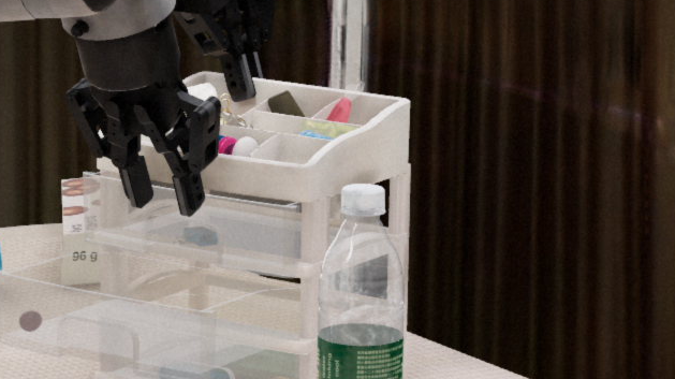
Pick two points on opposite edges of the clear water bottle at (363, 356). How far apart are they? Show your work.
Real span ~ 6.3 cm
Endpoints: (316, 356), (403, 357)
Span in pixels = sqrt((403 - 316)**2 + (357 - 356)**2) = 87 px
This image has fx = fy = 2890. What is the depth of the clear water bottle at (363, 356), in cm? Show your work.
Depth = focal length * real span / span in pixels = 2890 * 6.3 / 87 = 209.3 cm
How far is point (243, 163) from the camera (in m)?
2.269
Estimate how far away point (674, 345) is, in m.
2.891
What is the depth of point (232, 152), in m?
2.309
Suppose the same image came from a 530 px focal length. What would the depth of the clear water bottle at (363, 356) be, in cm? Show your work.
Depth = focal length * real span / span in pixels = 530 * 6.3 / 87 = 38.4 cm
